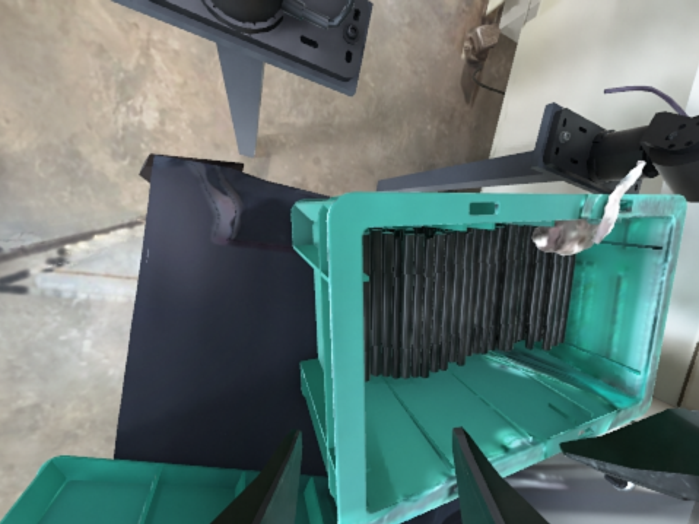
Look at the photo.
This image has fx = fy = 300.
Along the viewing direction, how far away is the spot at pixel (393, 216)? Answer in mm. Just the number. -> 154
between the spot at pixel (657, 454) and the spot at pixel (301, 502) which is further from camera -> spot at pixel (301, 502)
the spot at pixel (515, 457) vs the spot at pixel (644, 386), which is further away -> spot at pixel (644, 386)
Estimate the distance from the camera to the spot at pixel (581, 410). Answer in mm. Just the number. -> 253
Looking at this photo, what's the depth of the spot at pixel (228, 91)? Answer in mm. Just the number. -> 424
